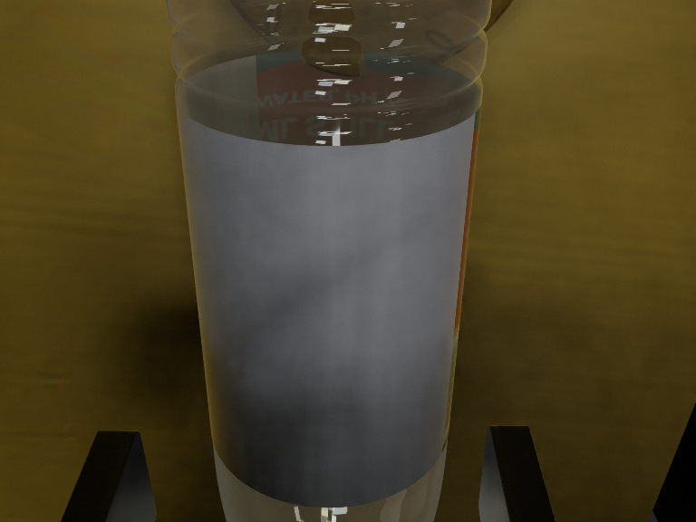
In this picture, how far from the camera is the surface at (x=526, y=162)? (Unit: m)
approximately 0.201 m
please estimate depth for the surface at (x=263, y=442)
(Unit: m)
approximately 0.168 m
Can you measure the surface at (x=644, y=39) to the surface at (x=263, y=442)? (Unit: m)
approximately 0.133 m
